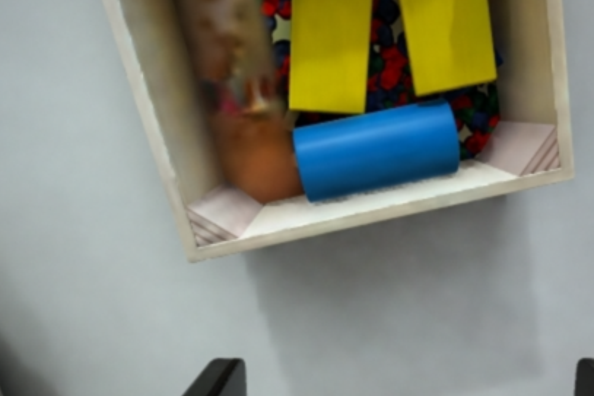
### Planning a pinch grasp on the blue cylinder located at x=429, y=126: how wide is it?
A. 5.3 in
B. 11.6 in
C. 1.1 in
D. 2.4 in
C

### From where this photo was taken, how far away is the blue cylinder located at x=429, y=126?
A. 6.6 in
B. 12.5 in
A

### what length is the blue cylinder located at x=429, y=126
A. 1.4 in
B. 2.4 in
B

